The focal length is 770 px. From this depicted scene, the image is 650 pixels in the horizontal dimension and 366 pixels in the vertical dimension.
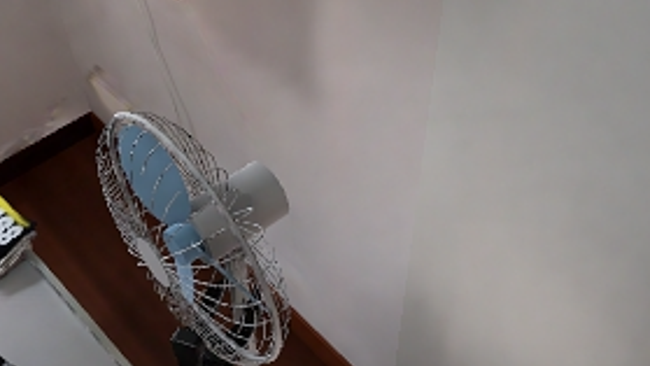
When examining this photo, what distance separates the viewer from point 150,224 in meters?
2.486

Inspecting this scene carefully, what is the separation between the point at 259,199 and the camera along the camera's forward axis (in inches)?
43.87

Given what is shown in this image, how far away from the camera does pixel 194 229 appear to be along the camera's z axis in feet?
3.560

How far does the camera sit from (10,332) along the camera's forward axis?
1.374 m

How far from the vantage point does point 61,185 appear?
2605mm

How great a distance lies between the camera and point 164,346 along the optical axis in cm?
218.4

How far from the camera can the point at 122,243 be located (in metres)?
2.434

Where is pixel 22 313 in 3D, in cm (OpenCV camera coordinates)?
(-58.3, 25.3, 140.2)

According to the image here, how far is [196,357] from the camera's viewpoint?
1128mm

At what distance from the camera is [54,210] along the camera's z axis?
252.5cm
